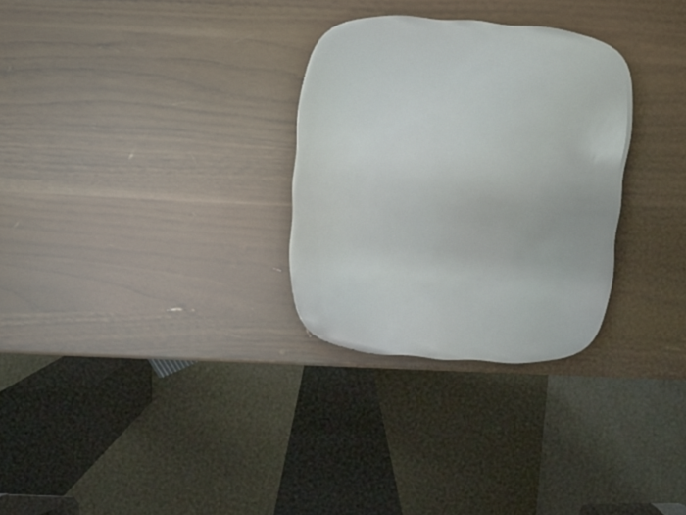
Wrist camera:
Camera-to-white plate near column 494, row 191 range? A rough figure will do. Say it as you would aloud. thirty-six centimetres
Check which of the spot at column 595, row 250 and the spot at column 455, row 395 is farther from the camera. the spot at column 455, row 395
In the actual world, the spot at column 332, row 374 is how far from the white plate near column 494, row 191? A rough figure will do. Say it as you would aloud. seventy-seven centimetres
